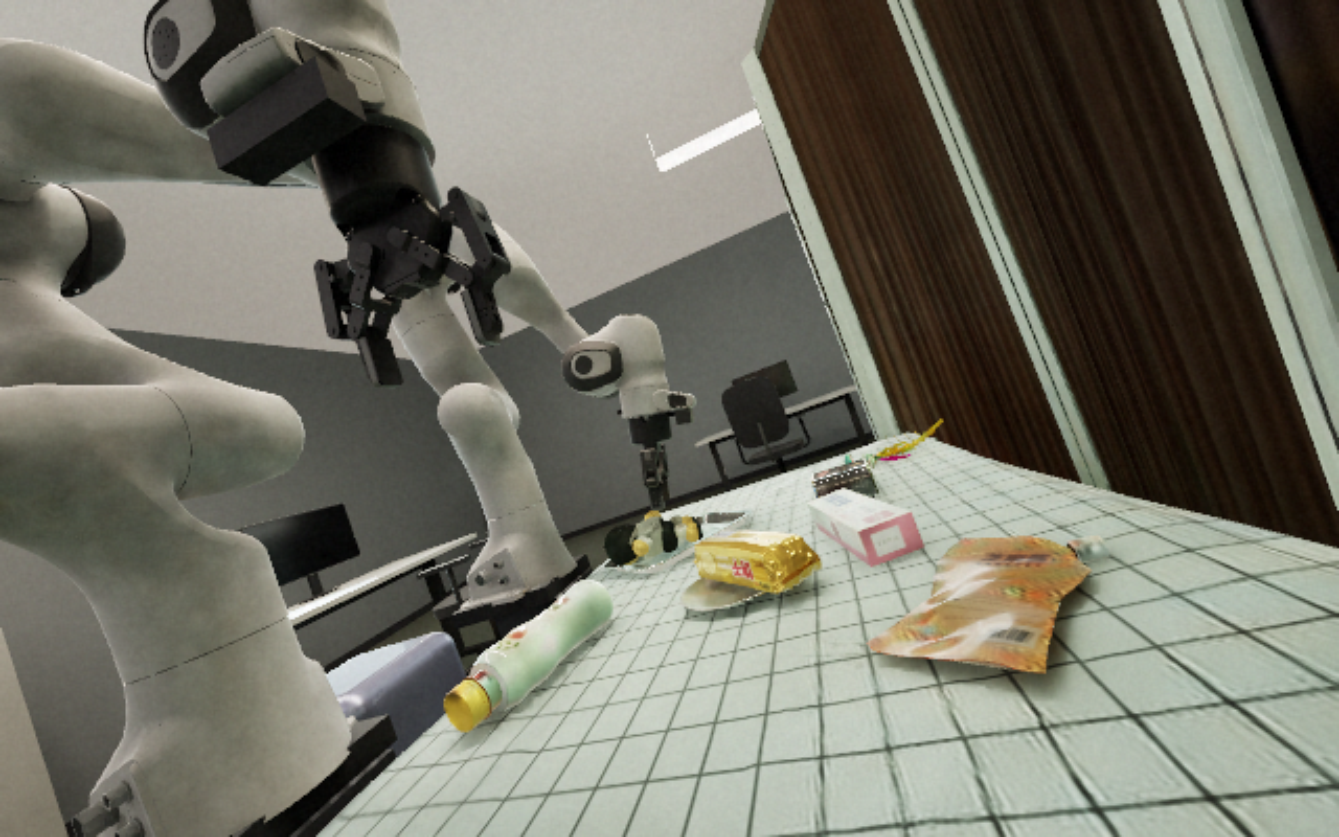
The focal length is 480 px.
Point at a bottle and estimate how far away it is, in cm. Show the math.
Position in the image: (568, 626)
Edge pixels: (523, 623), (556, 667)
Apparent size = √((556 − 523)² + (667 − 623)²) = 55 px
Actual size ≈ 5.6 cm
Depth = focal length × actual size ÷ apparent size = 480 × 5.6 ÷ 55 = 48.9 cm
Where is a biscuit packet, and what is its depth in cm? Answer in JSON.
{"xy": [766, 561], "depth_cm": 47.4}
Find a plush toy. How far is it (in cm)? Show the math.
Position in the image: (657, 536)
Edge pixels: (606, 555), (694, 517)
Apparent size = √((694 − 606)² + (555 − 517)²) = 96 px
Actual size ≈ 16.8 cm
Depth = focal length × actual size ÷ apparent size = 480 × 16.8 ÷ 96 = 84.0 cm
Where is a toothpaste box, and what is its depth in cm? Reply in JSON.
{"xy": [858, 528], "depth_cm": 49.2}
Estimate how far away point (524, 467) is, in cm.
89.1
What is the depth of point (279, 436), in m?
0.499
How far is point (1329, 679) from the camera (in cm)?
20.6
